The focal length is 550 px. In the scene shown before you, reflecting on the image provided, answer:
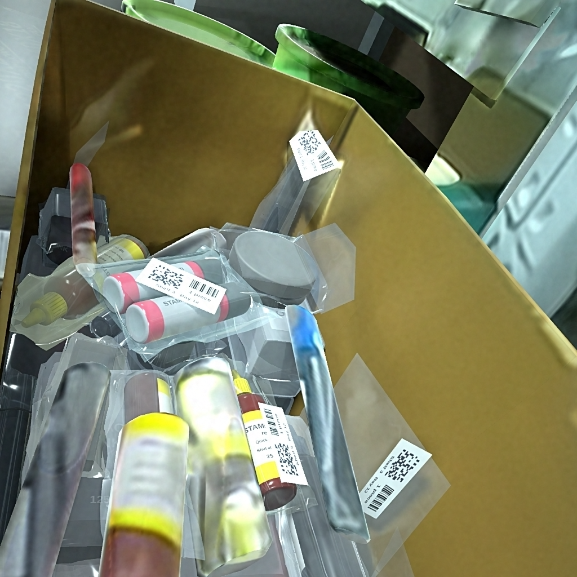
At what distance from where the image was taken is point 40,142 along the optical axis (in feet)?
1.174

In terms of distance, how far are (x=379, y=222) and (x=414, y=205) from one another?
30 millimetres

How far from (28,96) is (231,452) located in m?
0.606

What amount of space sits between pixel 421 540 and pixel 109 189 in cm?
29.6

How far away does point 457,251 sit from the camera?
10.57 inches

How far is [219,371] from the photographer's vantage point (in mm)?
318

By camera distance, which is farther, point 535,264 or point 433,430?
point 535,264

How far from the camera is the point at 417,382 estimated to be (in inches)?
10.87

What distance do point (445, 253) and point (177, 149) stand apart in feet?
0.661

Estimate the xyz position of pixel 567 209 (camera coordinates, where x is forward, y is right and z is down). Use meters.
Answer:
(0.280, 0.141, -0.040)

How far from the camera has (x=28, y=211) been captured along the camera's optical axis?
0.389 metres

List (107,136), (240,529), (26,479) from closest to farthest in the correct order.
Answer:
(26,479) → (240,529) → (107,136)

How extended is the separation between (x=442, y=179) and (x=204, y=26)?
0.613 meters

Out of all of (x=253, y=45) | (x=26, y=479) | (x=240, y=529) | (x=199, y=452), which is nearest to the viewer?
(x=26, y=479)

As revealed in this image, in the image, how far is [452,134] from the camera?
357 mm

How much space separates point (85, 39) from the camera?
1.059ft

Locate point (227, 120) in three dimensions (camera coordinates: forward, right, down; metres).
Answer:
(0.372, -0.041, -0.113)

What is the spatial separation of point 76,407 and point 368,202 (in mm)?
202

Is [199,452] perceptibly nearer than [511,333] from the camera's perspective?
No

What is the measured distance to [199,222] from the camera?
1.386 feet

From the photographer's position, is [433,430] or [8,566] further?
[433,430]

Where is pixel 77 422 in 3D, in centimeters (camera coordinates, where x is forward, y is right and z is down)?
(24.7, -9.4, 6.0)

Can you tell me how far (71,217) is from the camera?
35.0cm
